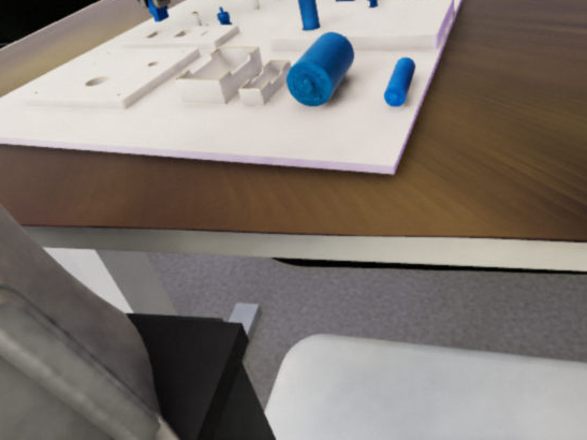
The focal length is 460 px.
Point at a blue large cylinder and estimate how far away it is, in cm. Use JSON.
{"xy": [302, 79], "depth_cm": 31.0}
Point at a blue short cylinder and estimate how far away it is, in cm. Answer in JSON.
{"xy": [308, 5], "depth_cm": 40.3}
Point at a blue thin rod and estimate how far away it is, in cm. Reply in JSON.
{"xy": [391, 94], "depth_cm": 29.9}
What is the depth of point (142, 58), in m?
0.430
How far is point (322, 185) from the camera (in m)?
0.255
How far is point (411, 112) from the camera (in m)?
0.295
